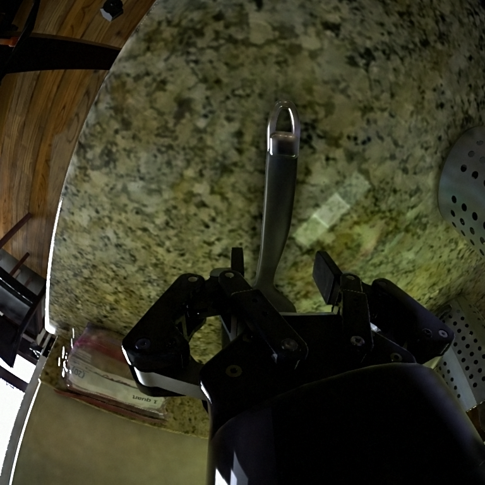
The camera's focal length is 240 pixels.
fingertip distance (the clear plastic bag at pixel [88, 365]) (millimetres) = 317
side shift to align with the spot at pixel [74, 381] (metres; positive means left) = 0.284
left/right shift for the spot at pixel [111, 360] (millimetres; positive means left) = 210
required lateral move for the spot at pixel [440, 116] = right
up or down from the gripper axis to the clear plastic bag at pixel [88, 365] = down
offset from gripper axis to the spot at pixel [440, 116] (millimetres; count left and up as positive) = -150, 126
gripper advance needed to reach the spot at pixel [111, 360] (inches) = 1.8
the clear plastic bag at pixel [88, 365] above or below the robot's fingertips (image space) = below
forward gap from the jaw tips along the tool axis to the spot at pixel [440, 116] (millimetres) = 17
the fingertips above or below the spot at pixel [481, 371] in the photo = above
